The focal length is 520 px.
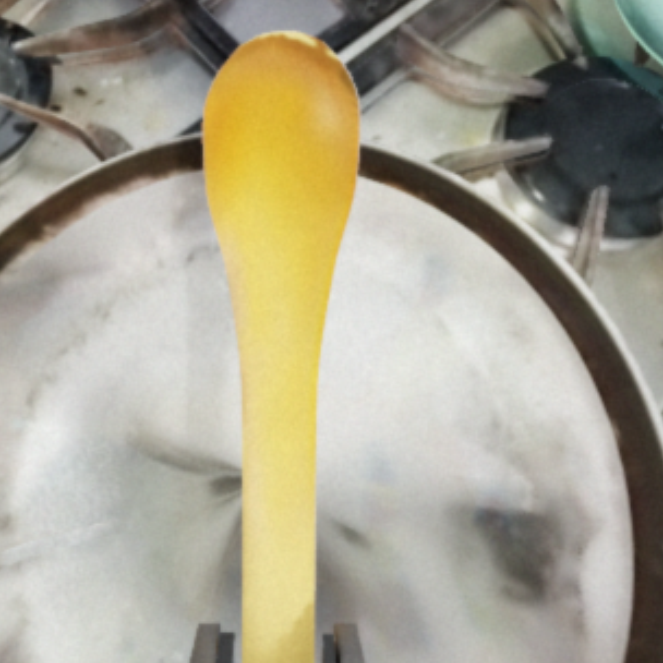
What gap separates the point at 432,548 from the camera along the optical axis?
0.680ft

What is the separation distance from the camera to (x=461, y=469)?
0.21 metres

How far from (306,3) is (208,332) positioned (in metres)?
0.23

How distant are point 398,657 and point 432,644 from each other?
13 mm

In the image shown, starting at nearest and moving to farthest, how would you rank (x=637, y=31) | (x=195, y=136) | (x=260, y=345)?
(x=260, y=345), (x=195, y=136), (x=637, y=31)

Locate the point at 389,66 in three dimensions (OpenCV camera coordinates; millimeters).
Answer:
(30, -150, 275)

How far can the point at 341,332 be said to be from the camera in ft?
0.72

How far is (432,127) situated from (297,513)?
0.790ft

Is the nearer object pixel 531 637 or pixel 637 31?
pixel 531 637

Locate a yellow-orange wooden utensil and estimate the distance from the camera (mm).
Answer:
[264, 121], 140 mm

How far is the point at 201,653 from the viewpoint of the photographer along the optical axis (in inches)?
3.99

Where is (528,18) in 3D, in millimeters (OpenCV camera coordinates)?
(120, -196, 310)

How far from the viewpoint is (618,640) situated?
187 millimetres

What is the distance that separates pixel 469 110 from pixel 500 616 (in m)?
0.24

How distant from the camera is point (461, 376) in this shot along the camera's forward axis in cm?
21.8

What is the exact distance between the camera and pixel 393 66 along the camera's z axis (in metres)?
0.28

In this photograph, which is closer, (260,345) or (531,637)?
(260,345)

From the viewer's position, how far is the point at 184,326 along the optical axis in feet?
0.71
